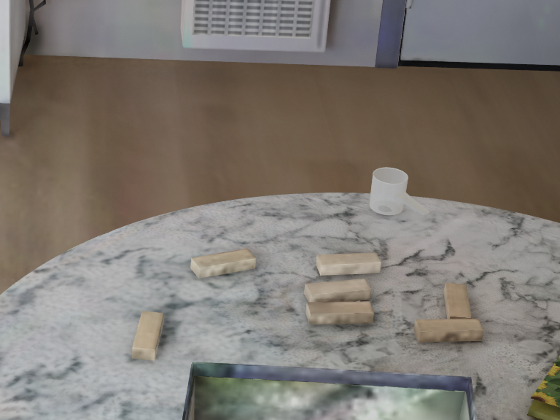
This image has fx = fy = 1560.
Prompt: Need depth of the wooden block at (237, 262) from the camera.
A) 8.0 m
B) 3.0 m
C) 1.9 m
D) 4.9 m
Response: C

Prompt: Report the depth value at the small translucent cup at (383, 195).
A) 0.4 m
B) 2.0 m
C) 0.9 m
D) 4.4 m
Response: B

